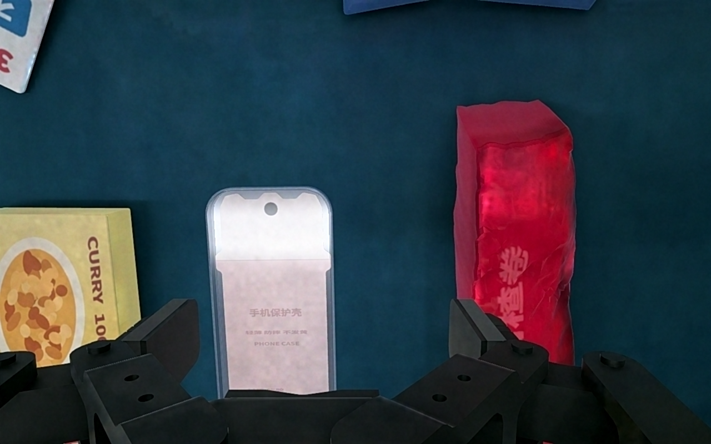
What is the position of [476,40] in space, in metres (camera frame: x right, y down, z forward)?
(0.063, -0.095, 0.234)

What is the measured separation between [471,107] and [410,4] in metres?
0.062

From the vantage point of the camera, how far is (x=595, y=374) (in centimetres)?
9.4

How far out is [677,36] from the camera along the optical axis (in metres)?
0.233

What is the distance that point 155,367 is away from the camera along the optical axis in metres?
0.087

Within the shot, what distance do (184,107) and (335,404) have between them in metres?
0.203

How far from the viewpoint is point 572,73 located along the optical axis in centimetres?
23.6

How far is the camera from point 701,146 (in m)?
0.242

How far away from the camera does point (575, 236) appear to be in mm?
250

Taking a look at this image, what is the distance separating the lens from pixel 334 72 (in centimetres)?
23.7

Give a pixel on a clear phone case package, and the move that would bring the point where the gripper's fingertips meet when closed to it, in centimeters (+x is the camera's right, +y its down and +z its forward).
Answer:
(290, 324), offset (-2.6, 2.2, 9.1)

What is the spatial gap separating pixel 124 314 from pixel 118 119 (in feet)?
0.348

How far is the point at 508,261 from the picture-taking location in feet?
0.632

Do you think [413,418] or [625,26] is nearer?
[413,418]

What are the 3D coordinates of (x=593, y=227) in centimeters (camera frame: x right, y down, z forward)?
(13.3, 0.3, 24.9)

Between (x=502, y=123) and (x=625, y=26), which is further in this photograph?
(x=625, y=26)

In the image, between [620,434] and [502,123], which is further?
[502,123]

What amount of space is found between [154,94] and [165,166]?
3.9cm
